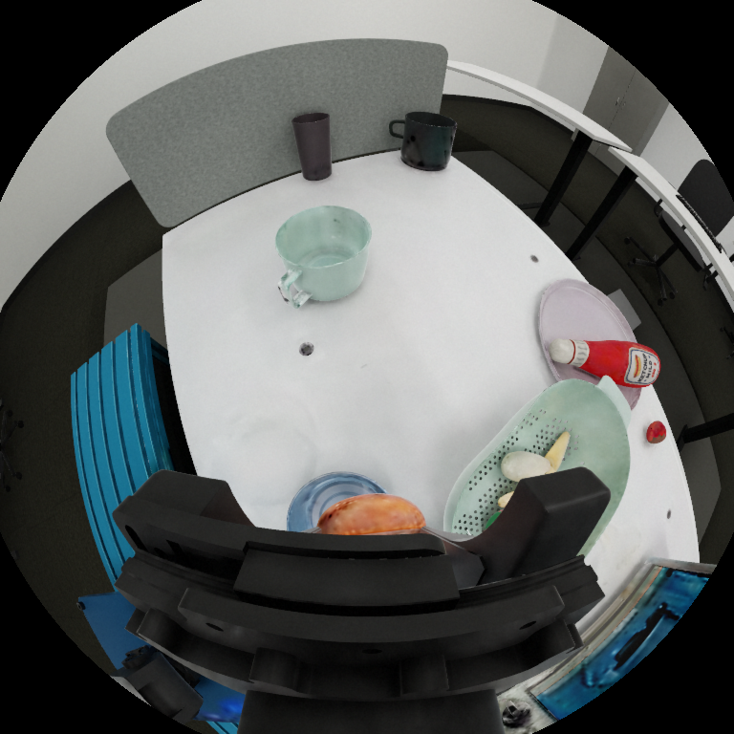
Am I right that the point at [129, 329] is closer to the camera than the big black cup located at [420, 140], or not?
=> nope
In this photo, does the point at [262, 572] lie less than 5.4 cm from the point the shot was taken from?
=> yep
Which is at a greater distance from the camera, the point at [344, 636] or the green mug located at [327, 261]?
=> That would be the green mug located at [327, 261].
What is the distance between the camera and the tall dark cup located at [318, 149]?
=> 43.7 cm or so.
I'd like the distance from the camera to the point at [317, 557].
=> The camera is 3.2 cm from the point at [317, 557].
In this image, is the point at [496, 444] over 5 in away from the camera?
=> yep
